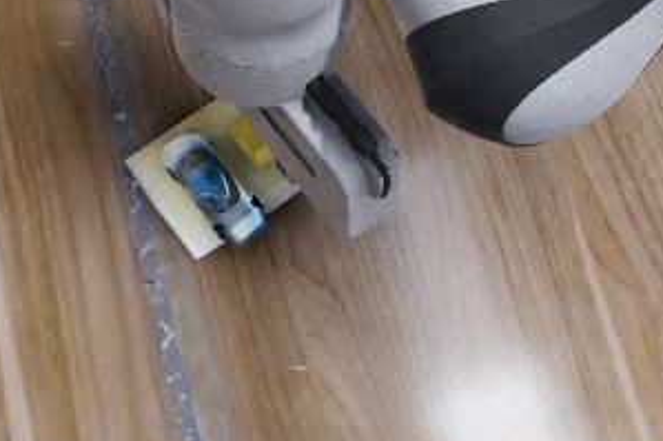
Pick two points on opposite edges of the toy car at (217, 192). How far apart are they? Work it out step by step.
True size ≈ 7.7 cm
Edge pixels: (175, 137), (254, 239)
Size in pixels = √((254 − 175)² + (239 − 137)²) = 129 px
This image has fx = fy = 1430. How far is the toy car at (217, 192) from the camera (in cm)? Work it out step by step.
Depth = focal length × true size ÷ size in pixels = 1430 × 7.7 ÷ 129 = 85.4 cm
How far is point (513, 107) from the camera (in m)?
0.569
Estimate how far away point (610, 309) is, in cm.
83.0
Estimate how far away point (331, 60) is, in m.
0.686
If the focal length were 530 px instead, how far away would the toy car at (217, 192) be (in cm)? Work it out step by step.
Depth = focal length × true size ÷ size in pixels = 530 × 7.7 ÷ 129 = 31.6 cm
